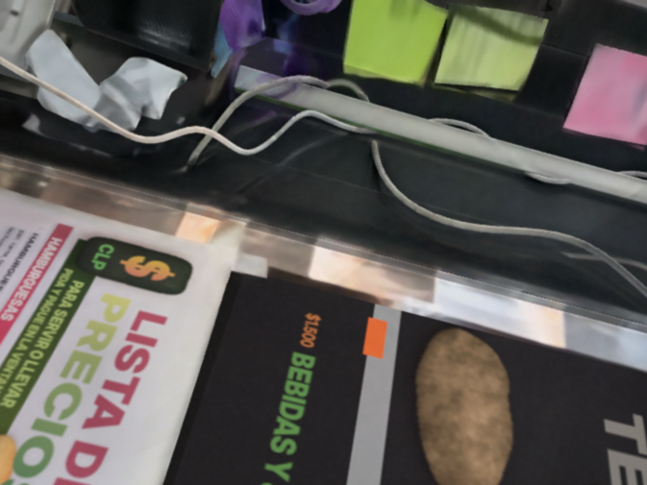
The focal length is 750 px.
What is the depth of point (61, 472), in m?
0.410
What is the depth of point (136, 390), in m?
0.454
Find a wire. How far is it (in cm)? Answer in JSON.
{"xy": [435, 216], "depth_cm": 58.4}
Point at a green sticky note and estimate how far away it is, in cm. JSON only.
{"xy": [417, 30], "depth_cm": 59.7}
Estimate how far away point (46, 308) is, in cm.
48.1
